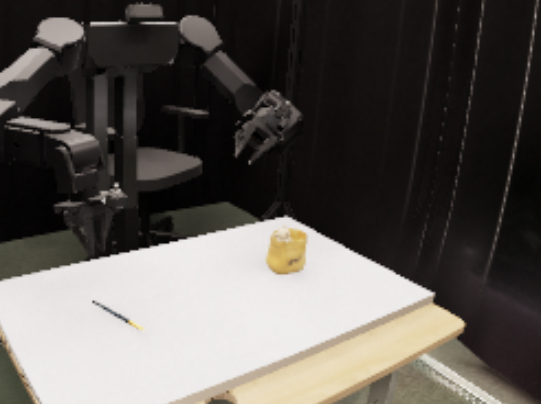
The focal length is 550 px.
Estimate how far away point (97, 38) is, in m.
1.25
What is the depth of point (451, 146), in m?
2.16
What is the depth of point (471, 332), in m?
2.17
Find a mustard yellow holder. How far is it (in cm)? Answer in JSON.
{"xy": [286, 253], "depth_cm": 114.5}
